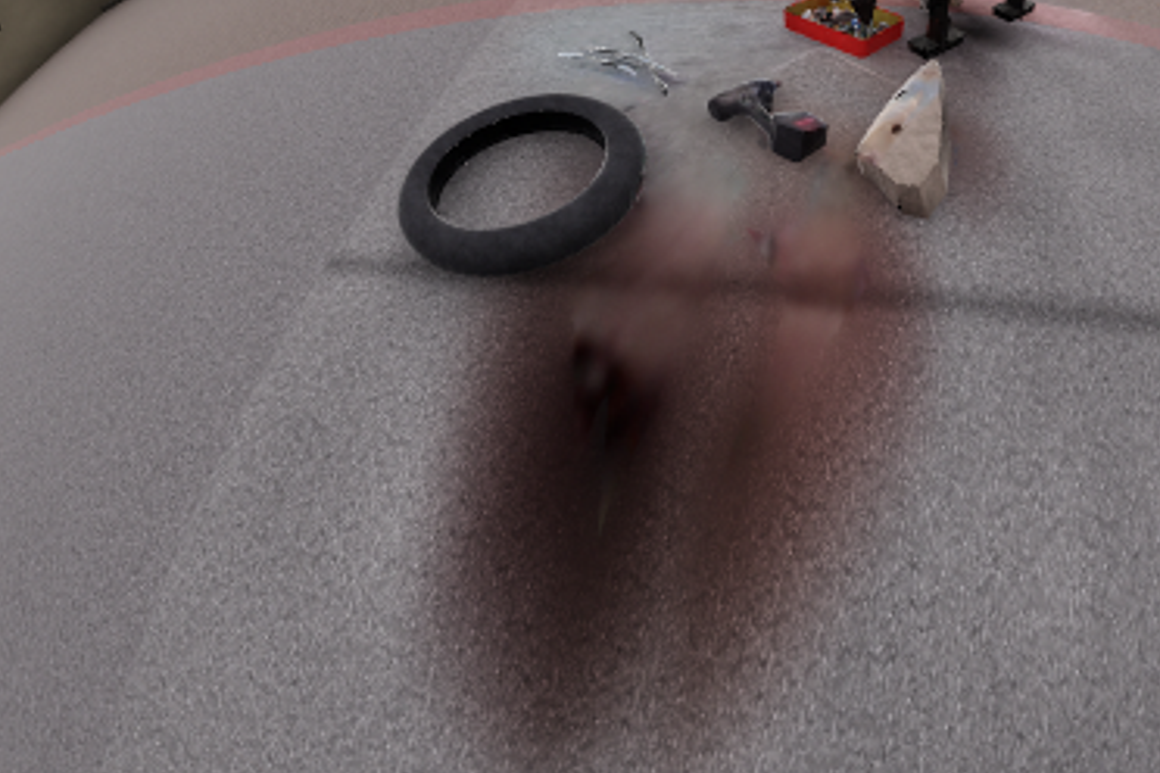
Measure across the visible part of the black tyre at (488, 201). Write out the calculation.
True span ≈ 50.7 cm
Edges: (407, 242), (637, 127)
Span in pixels = √((637 − 407)² + (242 − 127)²) = 257 px
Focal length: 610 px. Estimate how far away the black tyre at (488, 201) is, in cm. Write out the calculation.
Distance = focal length × true span ÷ span in pixels = 610 × 50.7 ÷ 257 = 120.3 cm
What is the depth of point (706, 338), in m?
0.948
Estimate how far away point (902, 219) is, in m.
1.015
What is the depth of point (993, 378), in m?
0.789
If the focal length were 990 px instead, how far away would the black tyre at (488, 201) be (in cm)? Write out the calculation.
Distance = focal length × true span ÷ span in pixels = 990 × 50.7 ÷ 257 = 195.3 cm
